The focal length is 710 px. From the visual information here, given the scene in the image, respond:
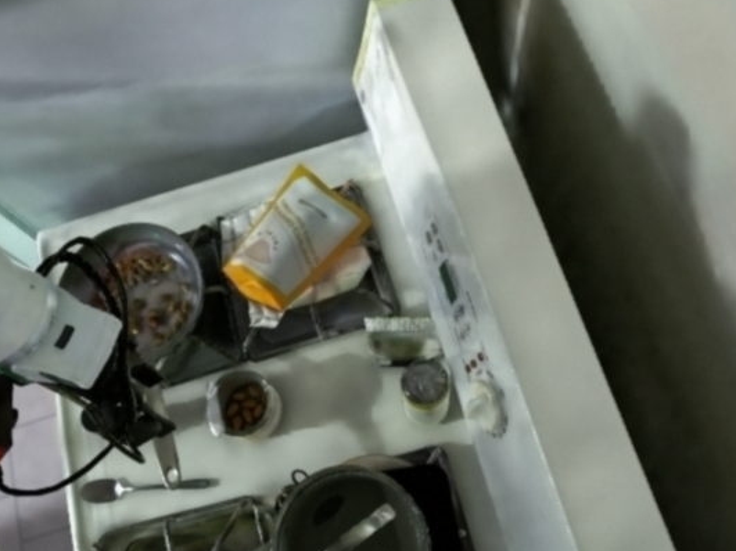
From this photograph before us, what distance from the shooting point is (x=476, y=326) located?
0.710 m

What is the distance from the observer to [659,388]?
908mm

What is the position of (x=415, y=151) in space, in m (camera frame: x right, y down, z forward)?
(0.050, -0.134, 0.777)

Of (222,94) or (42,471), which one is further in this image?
(42,471)

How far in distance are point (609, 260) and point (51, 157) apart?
0.758 meters

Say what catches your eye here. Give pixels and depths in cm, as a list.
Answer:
- grey frying pan [185,269]: 97.0 cm
- open can [221,403]: 92.6 cm
- grate [222,539]: 84.8 cm

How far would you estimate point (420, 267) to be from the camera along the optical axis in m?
0.825

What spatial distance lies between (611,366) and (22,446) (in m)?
1.573

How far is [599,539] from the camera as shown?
59.8cm

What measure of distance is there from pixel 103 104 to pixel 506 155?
20.03 inches

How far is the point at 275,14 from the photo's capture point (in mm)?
835

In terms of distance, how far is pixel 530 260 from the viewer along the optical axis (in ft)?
2.259

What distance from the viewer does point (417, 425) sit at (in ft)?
3.005

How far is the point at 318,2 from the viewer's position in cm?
83.7

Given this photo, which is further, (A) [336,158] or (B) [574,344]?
(A) [336,158]

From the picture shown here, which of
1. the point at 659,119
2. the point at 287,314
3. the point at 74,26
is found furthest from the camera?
the point at 287,314

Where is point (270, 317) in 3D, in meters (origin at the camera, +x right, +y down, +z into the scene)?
(-0.129, 0.056, 0.931)

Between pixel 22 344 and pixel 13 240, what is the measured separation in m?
0.641
